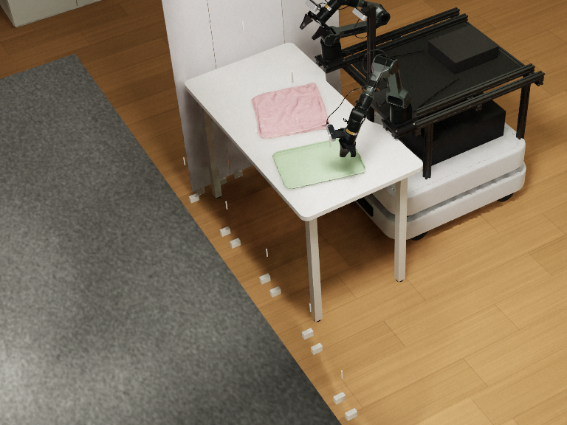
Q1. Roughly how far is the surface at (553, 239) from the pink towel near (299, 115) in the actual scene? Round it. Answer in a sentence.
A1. The surface at (553, 239) and the pink towel near (299, 115) are 1.5 meters apart.

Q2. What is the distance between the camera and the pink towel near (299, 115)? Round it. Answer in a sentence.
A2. Judging by eye, the pink towel near (299, 115) is 4.8 meters from the camera.

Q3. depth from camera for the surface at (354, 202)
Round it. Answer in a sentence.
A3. The estimated depth of the surface at (354, 202) from the camera is 5.4 meters.

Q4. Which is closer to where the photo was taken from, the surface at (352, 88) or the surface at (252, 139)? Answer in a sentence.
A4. Between the surface at (352, 88) and the surface at (252, 139), the lens is nearest to the surface at (252, 139).

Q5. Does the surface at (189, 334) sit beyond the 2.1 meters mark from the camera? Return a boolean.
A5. True

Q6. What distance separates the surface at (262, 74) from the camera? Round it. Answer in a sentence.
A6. Judging by eye, the surface at (262, 74) is 5.0 meters from the camera.

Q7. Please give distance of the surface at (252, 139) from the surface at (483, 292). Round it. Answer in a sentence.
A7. In the real scene, the surface at (252, 139) and the surface at (483, 292) are separated by 1.3 meters, point to point.

